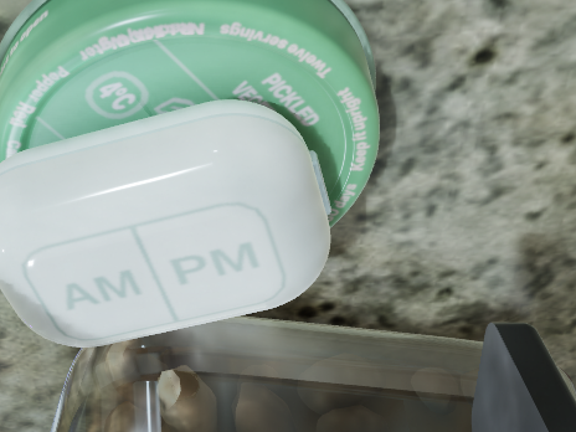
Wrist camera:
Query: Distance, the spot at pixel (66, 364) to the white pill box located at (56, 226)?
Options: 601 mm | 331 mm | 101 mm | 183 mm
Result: 101 mm
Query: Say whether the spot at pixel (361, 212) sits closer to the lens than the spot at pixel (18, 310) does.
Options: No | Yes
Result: No
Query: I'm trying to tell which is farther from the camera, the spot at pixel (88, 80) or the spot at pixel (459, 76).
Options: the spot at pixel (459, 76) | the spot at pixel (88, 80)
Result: the spot at pixel (459, 76)
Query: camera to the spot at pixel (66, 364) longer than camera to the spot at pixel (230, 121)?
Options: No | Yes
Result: Yes
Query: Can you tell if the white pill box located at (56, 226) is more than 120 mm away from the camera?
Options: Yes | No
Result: Yes
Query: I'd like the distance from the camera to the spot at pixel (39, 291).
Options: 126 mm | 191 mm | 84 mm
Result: 191 mm
